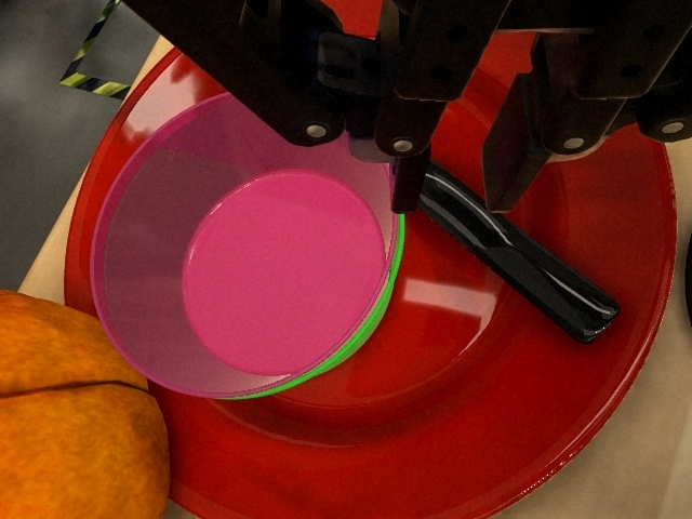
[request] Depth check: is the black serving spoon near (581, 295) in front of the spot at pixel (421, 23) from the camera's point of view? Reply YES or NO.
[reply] NO
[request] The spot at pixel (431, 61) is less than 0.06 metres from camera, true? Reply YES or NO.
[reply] NO
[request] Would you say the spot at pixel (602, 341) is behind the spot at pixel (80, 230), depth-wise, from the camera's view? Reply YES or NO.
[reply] NO
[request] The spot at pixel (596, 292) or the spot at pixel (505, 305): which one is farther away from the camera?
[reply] The spot at pixel (505, 305)
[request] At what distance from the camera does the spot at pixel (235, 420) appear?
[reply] 0.231 metres
